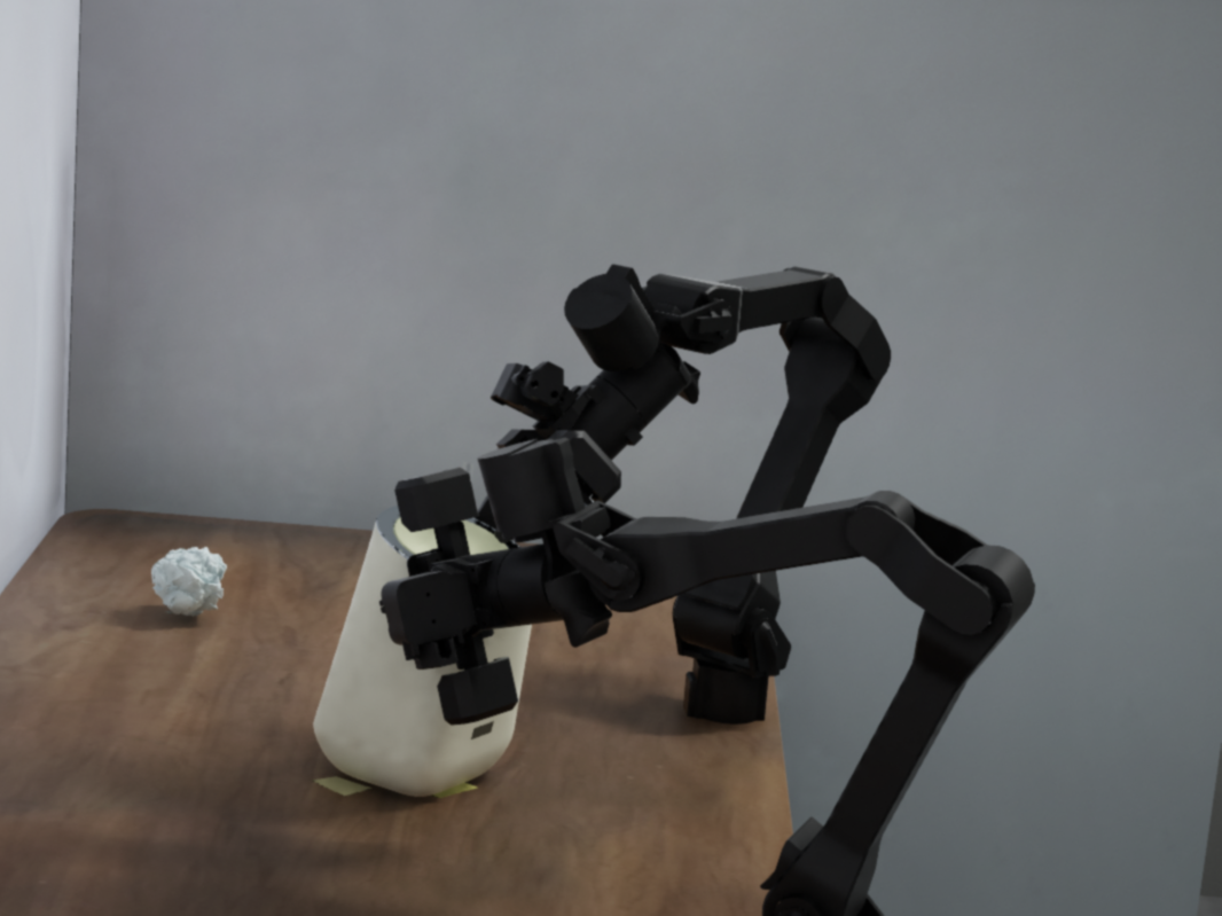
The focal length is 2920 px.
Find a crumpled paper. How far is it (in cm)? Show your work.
Location: (173, 576)
Endpoints: (152, 581), (219, 581)
Span in pixels = 219 − 152 = 67 px
True span ≈ 6.2 cm
Distance = focal length × true span ÷ span in pixels = 2920 × 6.2 ÷ 67 = 270.2 cm
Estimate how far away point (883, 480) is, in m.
3.025
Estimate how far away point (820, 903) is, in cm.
204.4
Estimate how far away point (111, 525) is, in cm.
301.4
